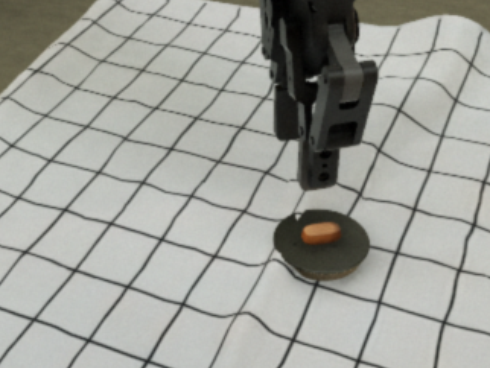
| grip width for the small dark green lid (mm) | 59 |
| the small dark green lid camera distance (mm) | 535 |
